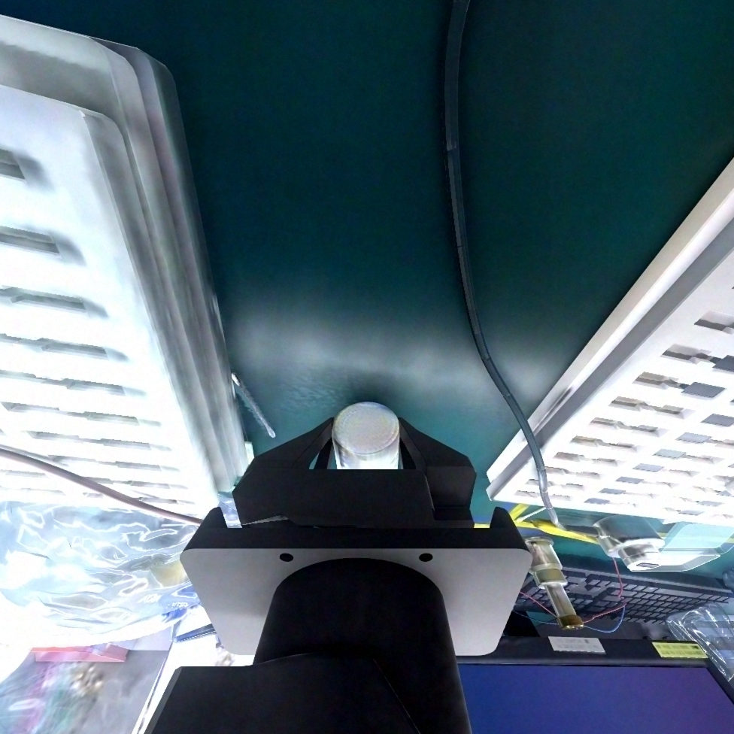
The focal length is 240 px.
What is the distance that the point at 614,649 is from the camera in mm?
351

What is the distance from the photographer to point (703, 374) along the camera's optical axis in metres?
0.14

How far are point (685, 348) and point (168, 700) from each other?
250 millimetres

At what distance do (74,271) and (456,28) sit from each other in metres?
0.15

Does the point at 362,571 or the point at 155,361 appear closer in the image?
the point at 362,571

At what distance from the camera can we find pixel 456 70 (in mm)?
85

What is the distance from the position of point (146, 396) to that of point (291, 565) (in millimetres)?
107

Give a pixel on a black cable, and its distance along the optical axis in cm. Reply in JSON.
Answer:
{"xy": [455, 180], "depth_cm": 10.2}

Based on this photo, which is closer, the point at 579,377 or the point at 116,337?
the point at 116,337

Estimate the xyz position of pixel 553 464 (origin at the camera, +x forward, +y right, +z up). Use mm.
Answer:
(192, 154, -80)

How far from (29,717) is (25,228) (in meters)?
0.83

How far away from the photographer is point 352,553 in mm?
68

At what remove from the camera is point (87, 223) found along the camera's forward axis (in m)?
0.08

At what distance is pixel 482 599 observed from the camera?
7.6 cm

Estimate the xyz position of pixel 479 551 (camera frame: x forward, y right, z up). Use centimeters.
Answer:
(6.7, 3.2, -5.2)

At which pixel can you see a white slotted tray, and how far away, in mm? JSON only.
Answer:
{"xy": [620, 322], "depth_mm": 133}

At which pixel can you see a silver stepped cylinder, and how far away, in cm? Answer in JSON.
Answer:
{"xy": [632, 533], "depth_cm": 26.8}

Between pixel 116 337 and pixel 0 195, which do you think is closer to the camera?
pixel 0 195

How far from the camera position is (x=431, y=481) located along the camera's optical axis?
96 millimetres

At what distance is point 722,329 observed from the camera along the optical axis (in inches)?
4.98

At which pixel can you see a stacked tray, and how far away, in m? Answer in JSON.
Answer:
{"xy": [12, 63], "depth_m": 0.068}
